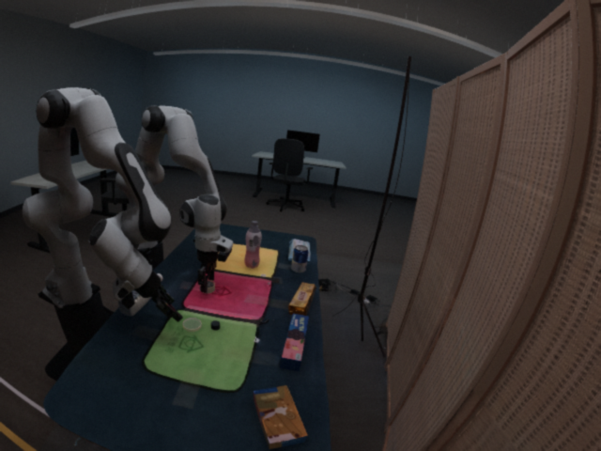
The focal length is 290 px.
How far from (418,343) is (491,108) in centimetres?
103.1

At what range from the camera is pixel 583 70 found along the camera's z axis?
26.5 centimetres

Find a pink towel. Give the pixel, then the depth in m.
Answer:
(237, 295), 1.031 m

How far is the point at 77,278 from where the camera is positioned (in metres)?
0.767

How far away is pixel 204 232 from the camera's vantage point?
0.912m

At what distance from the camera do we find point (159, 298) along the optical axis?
682mm

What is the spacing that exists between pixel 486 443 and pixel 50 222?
1281mm

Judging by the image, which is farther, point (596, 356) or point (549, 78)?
point (549, 78)

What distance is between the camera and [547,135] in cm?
42.6

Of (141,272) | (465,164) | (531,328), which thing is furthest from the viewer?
(465,164)

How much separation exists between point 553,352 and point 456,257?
676 mm

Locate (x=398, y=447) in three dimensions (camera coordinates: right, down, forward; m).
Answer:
(0.379, 0.858, 0.846)

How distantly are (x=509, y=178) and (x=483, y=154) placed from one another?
0.277 m

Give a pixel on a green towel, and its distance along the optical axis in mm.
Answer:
(213, 369), 682 mm

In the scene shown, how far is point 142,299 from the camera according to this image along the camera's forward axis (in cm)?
85.0

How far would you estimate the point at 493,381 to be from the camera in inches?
17.26

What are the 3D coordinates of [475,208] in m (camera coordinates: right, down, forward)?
(0.610, -0.061, 0.884)

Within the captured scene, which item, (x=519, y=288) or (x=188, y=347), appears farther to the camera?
(x=188, y=347)

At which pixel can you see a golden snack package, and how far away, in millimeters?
[300,295], 1015 millimeters

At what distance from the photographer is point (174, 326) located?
80.6 centimetres
